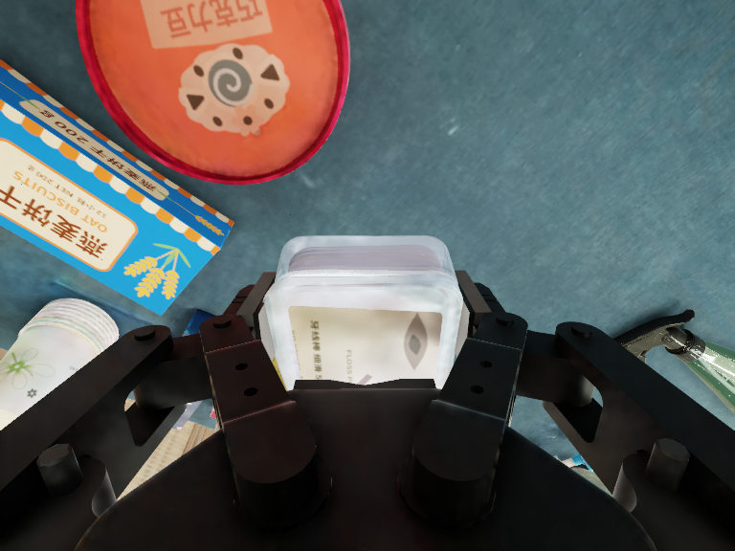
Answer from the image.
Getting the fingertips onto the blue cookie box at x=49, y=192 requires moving 22.4 centimetres left, 1.1 centimetres up and 14.9 centimetres forward.
